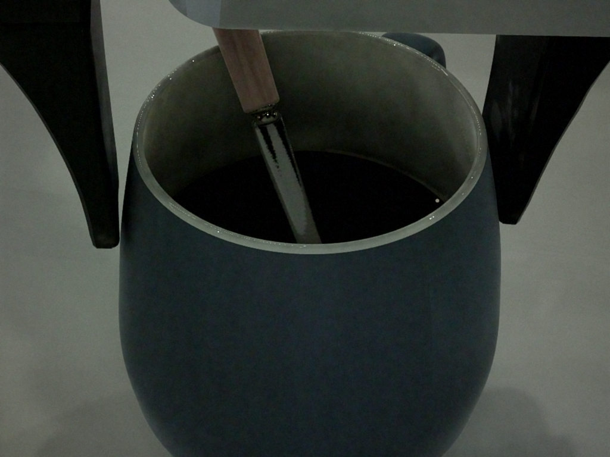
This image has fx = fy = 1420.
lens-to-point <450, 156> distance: 344 mm
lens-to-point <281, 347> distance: 296 mm
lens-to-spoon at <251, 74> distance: 326 mm
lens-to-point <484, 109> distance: 332 mm
